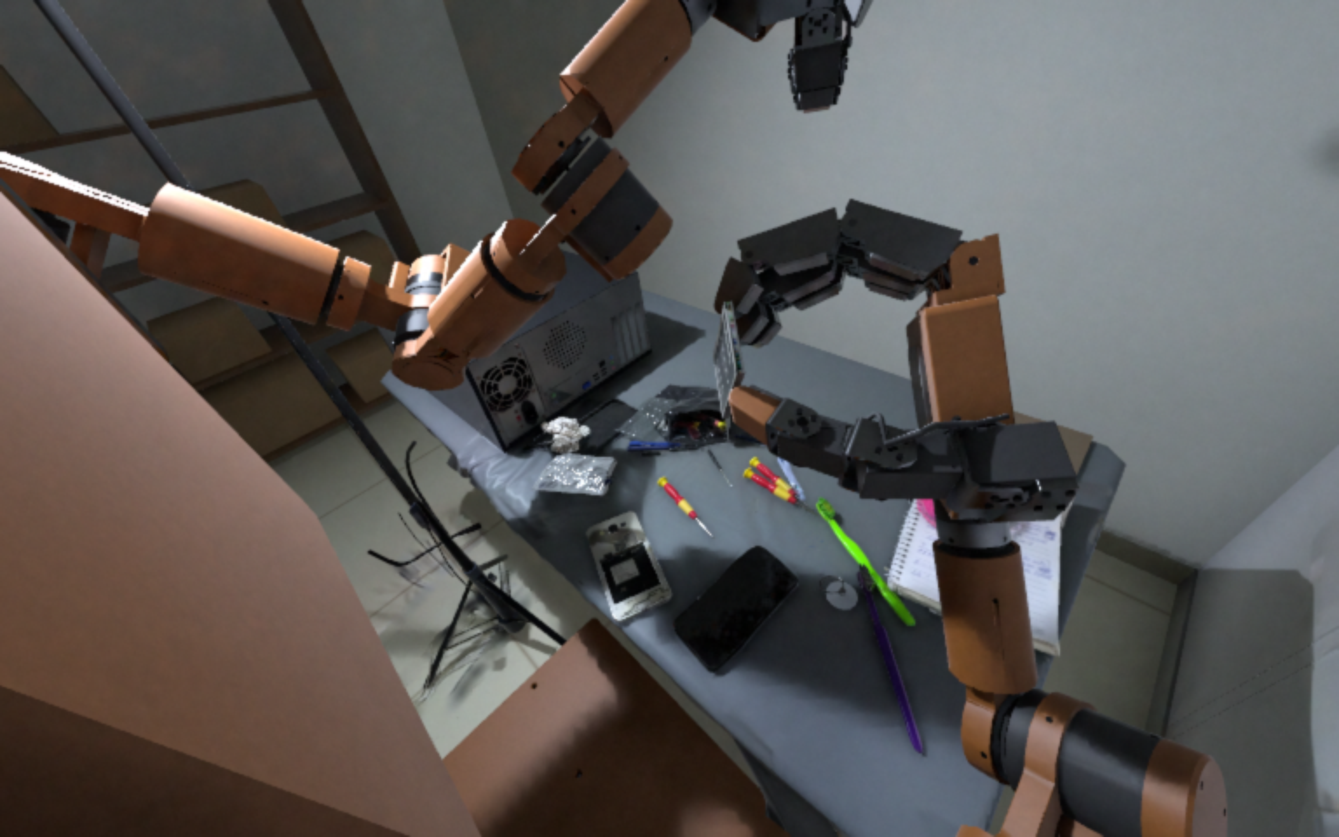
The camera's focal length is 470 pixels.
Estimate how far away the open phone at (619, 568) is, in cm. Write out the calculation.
Real span ≈ 7.2 cm
Opposite edges: (599, 577), (653, 554)
Apparent span = √((653 − 599)² + (577 − 554)²) = 59 px
Depth = focal length × real span / apparent span = 470 × 7.2 / 59 = 57.4 cm
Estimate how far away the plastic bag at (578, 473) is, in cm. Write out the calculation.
Real span ≈ 10.7 cm
Opposite edges: (542, 471), (609, 476)
Apparent span = √((609 − 542)² + (476 − 471)²) = 67 px
Depth = focal length × real span / apparent span = 470 × 10.7 / 67 = 75.1 cm
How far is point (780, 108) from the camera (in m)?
1.252
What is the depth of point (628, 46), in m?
0.314
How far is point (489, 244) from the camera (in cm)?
39.8
